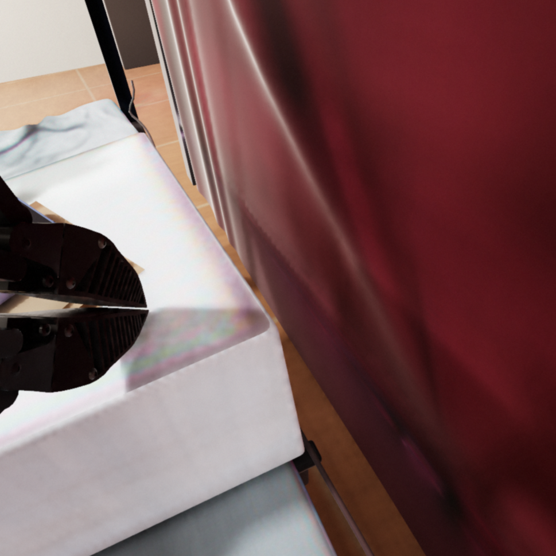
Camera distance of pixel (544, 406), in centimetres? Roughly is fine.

Close to 33 cm.

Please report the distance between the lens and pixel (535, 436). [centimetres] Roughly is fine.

Somewhere near 35 cm.

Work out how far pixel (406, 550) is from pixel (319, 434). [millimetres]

Roughly 219 mm.

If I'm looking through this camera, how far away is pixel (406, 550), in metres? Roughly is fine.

I'd estimate 0.61 m.

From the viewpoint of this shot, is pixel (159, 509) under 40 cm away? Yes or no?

Yes.

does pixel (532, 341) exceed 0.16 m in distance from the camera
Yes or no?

Yes.

